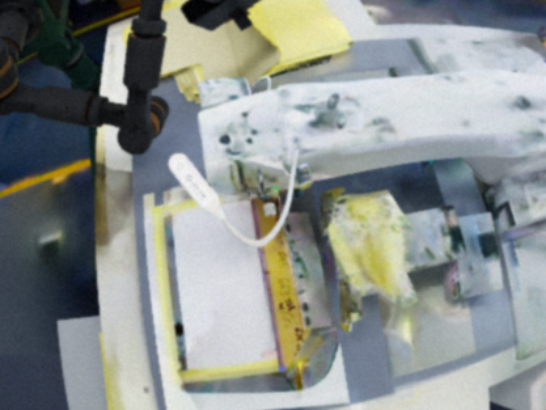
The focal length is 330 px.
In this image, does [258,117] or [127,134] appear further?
[127,134]

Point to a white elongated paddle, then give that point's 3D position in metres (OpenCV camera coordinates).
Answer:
(210, 198), at (-0.088, -0.010, 0.459)

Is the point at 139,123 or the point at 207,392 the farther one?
the point at 207,392

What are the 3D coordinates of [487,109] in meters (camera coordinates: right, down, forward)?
(0.341, -0.158, 0.439)

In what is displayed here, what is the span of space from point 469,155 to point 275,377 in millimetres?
546

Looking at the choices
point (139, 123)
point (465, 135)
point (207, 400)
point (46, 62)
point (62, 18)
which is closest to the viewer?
point (465, 135)

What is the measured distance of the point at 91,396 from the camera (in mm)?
706

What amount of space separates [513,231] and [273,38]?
714 millimetres

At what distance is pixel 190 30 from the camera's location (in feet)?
2.853

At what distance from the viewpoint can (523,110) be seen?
0.432 m

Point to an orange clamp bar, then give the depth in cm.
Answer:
[296, 267], 62.0 cm

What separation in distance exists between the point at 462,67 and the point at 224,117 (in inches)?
28.24

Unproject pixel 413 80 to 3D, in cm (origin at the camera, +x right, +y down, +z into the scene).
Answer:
(21.9, -19.6, 46.3)

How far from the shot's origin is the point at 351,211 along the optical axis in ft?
1.787

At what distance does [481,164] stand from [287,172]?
47.3 cm

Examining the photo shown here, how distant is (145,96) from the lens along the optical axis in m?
0.502

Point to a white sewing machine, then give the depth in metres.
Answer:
(343, 129), 0.432 metres

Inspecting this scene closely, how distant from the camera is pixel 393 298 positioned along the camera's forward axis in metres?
0.512

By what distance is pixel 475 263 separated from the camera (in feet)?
1.871

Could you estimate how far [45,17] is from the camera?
24.36 inches
